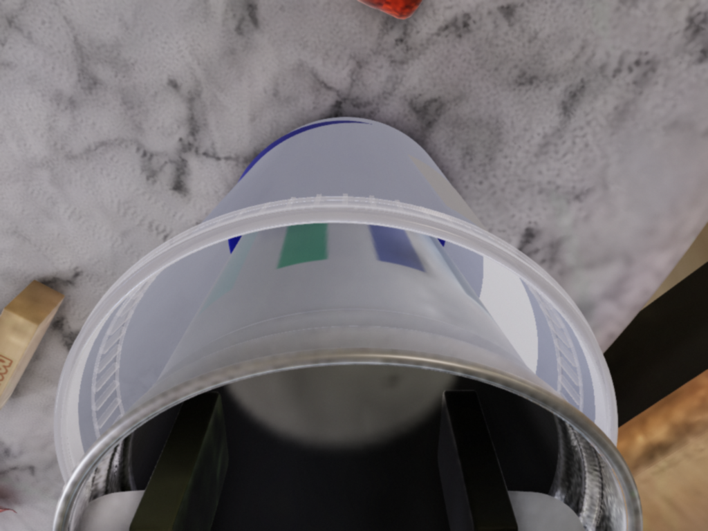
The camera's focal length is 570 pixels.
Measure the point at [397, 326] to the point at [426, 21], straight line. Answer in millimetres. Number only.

155

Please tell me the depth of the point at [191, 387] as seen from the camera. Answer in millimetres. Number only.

78

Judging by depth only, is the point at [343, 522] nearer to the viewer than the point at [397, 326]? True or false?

False

